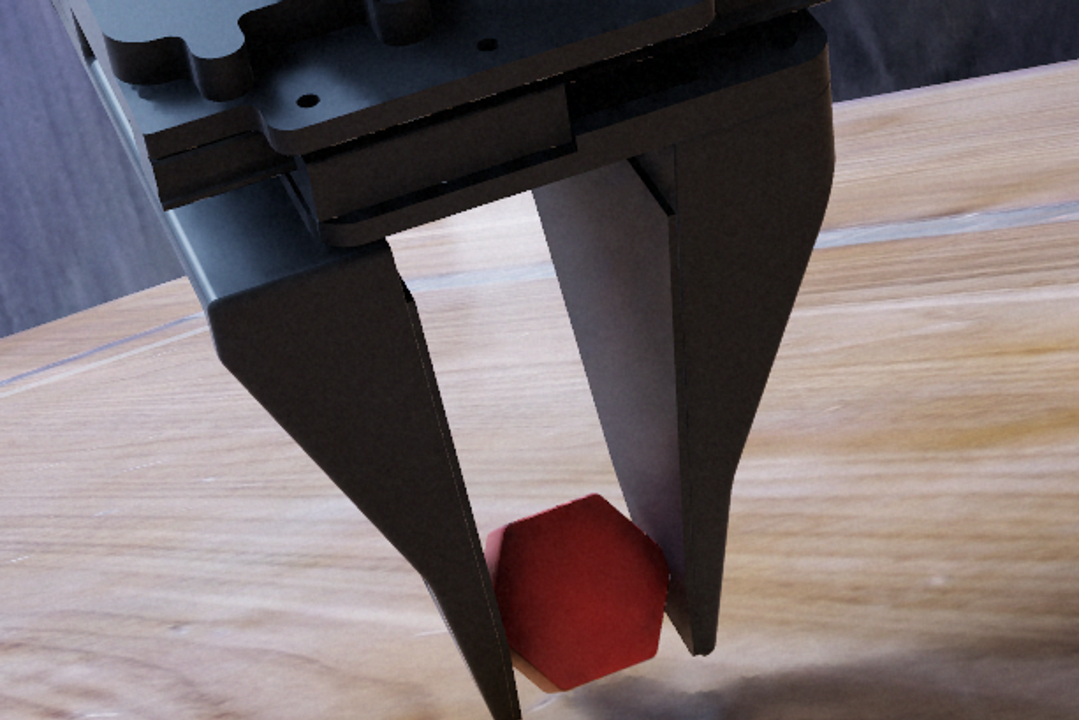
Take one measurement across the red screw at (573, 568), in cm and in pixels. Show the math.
Real size ≈ 2.2 cm
Endpoints: (551, 507), (611, 673)
Size in the image = √((611 - 551)² + (673 - 507)²) = 177 px
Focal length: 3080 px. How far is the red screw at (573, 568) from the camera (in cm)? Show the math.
Distance = focal length × real size / size in the image = 3080 × 2.2 / 177 = 38.3 cm
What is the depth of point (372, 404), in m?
0.340
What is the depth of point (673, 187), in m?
0.340
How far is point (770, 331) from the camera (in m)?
0.357
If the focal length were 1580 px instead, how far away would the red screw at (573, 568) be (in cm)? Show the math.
Distance = focal length × real size / size in the image = 1580 × 2.2 / 177 = 19.6 cm
